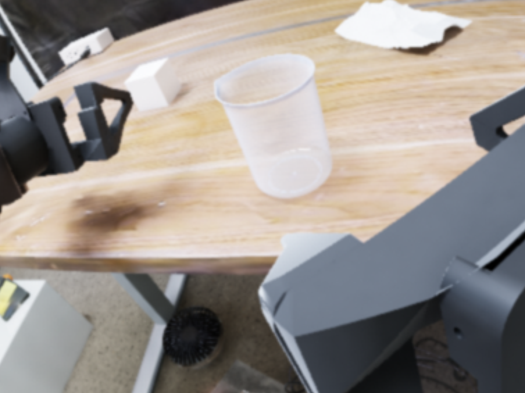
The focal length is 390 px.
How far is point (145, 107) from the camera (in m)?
0.542
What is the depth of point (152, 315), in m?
1.272
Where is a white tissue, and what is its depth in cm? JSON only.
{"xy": [402, 21], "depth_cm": 44.1}
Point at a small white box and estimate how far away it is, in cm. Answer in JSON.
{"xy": [156, 89], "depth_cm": 51.3}
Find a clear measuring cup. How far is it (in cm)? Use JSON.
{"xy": [272, 88], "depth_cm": 31.6}
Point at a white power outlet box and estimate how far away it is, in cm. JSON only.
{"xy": [95, 43], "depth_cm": 92.5}
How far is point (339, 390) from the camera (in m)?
0.056
